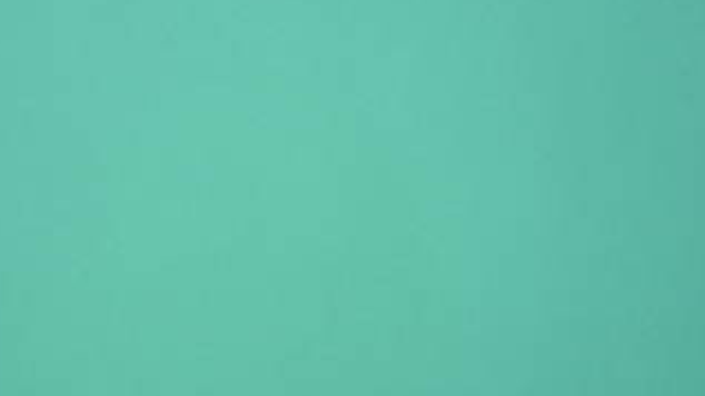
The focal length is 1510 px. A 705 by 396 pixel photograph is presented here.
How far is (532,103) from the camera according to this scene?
3.45 inches

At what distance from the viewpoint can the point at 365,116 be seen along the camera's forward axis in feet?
0.285

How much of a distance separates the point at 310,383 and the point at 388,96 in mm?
18

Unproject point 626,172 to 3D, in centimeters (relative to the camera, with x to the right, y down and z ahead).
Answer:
(1.6, -0.1, 8.8)

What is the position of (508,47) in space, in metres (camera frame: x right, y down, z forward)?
(0.009, -0.009, 0.087)

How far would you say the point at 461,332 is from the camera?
0.089 metres

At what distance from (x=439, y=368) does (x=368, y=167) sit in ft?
0.042

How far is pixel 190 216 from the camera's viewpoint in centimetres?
8.7

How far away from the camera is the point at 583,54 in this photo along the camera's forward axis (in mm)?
87

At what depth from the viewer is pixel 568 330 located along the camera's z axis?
0.090 metres

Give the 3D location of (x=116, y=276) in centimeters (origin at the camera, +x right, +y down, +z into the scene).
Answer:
(-1.4, 0.5, 8.7)

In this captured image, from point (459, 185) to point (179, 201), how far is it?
0.053ft

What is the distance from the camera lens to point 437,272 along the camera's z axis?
3.49 inches

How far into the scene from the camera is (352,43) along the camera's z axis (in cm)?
8.6

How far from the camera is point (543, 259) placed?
0.089m
